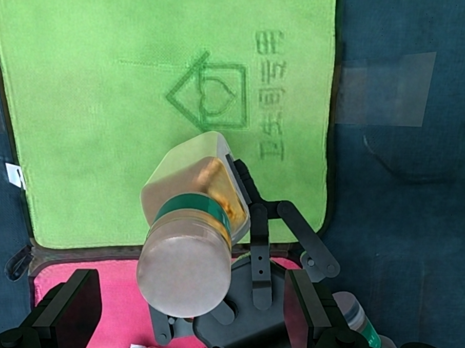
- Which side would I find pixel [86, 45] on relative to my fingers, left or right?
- left
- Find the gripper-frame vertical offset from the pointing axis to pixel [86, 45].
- up: 10.6 cm
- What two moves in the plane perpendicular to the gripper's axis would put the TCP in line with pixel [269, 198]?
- right: 5.7 cm, down: 3.2 cm
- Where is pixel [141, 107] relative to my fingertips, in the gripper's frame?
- left: 6.1 cm, up: 5.3 cm, forward: 21.9 cm
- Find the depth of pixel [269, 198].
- 36.3 cm
